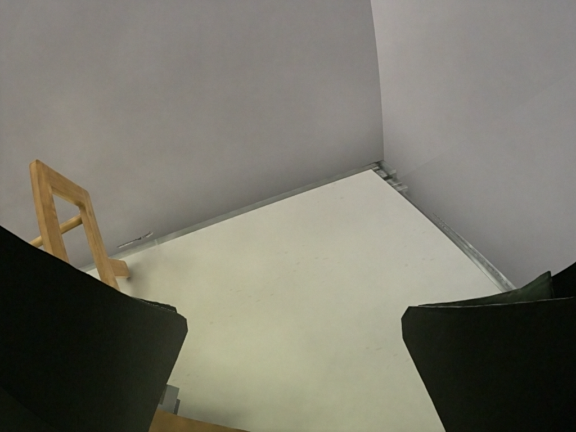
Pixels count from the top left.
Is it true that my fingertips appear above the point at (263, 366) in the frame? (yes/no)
Yes
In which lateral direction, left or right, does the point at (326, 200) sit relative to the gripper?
Right
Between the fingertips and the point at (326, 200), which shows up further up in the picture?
The point at (326, 200)
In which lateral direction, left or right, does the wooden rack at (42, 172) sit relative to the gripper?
Left
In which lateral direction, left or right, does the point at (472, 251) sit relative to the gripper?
Right
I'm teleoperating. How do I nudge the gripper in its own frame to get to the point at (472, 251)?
Right 28.3cm; down 13.9cm; forward 26.2cm
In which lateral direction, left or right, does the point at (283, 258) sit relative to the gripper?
Left
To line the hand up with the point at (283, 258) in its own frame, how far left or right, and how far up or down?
Left 1.1cm; down 14.4cm
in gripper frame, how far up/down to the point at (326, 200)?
Down 10.0cm
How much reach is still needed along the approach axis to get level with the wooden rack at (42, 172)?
17.3cm
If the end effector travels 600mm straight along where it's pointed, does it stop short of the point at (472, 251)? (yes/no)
No
